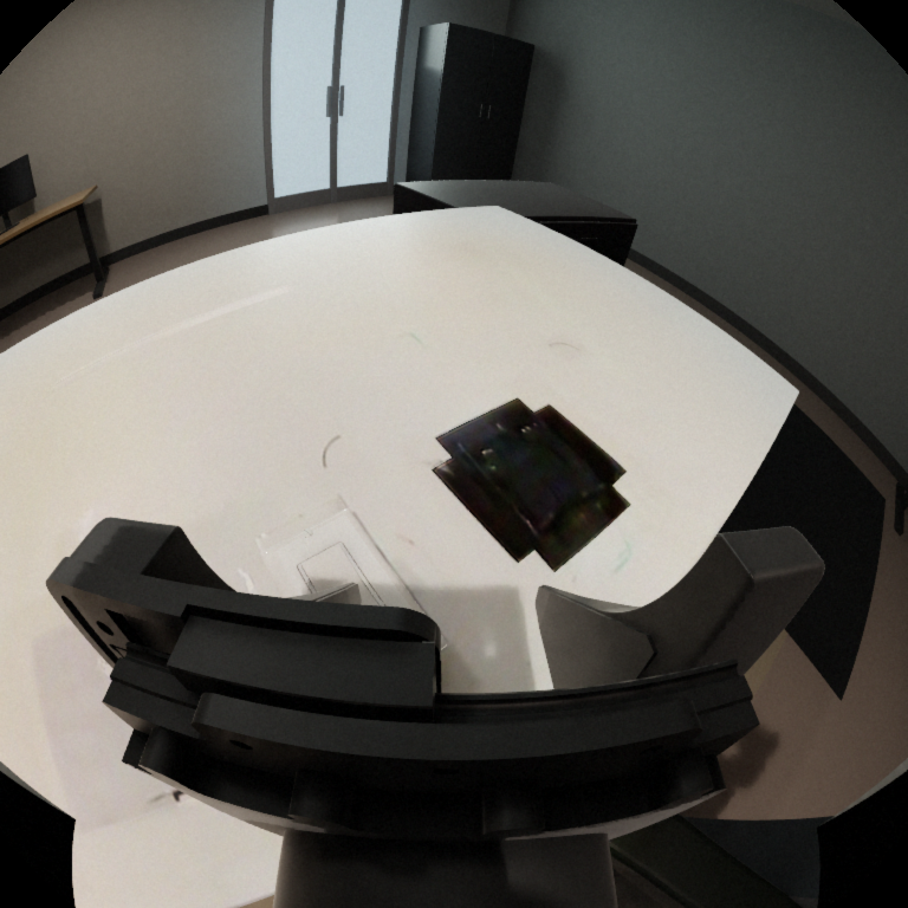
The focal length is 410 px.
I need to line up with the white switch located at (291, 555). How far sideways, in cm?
9.8 left
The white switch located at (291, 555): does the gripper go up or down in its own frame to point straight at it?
down
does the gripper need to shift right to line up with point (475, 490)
yes
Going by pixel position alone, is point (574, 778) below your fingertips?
yes
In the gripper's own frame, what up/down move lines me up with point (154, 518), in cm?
4.7 down
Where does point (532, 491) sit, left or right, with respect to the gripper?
right
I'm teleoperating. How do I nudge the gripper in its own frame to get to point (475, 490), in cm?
1.9 right, 5.7 down and 15.0 forward
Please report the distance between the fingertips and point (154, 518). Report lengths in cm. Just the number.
25.5
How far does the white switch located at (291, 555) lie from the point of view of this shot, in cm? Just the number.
23.2
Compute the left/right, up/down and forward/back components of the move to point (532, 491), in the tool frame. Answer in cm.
6.5 right, 6.1 down and 15.4 forward
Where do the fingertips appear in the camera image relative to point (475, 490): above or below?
below
